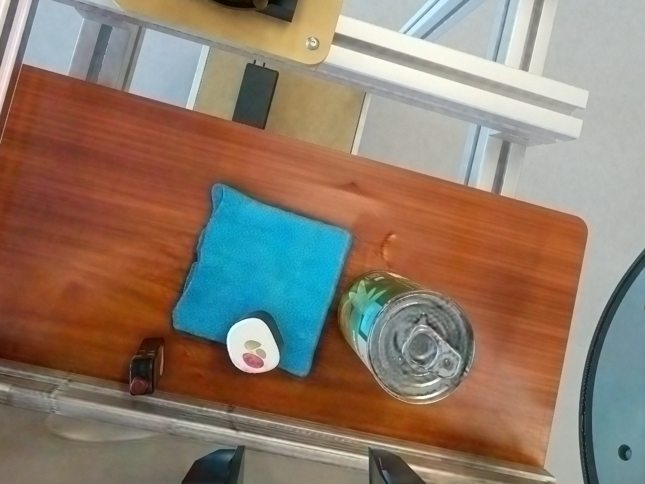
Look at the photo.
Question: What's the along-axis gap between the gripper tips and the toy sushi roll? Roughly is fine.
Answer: Approx. 11 centimeters

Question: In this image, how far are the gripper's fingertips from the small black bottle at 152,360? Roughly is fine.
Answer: Approx. 14 centimeters

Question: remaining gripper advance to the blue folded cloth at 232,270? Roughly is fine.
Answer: Approx. 14 centimeters

